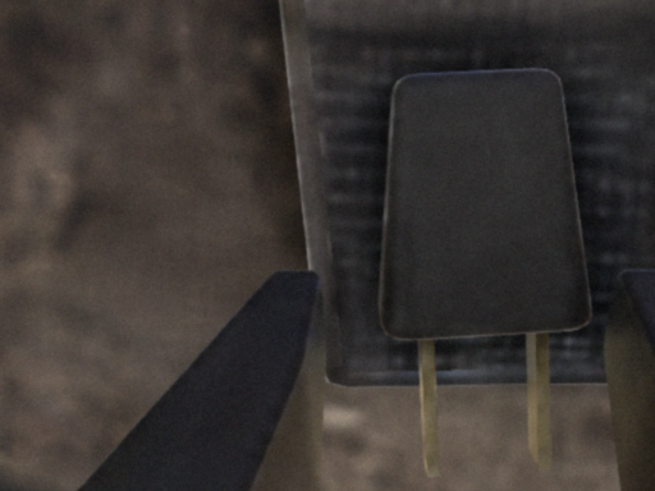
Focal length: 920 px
1. In which lateral direction, left or right, does the spot at (x=335, y=329) sit relative to the gripper? Reply in plain English.
Left, no doubt.
2. How far forward along the gripper's axis does the spot at (x=335, y=329) sit relative to the gripper's fingertips? Reply in plain English.
The spot at (x=335, y=329) is 0.015 m ahead.
3. How far ahead of the fingertips, along the approach axis, is the spot at (x=467, y=82)? Reply in plain English.
0.017 m ahead.
